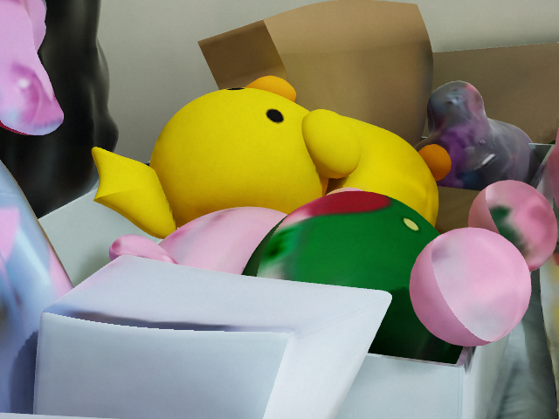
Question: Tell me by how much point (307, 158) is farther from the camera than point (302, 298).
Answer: 0.143 meters

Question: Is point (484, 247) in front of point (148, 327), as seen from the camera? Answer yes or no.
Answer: No

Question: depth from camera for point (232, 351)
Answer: 0.250 meters

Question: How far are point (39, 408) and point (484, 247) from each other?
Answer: 0.129 meters

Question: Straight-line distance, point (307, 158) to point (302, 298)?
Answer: 0.149 meters

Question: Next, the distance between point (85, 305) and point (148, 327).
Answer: 0.026 meters

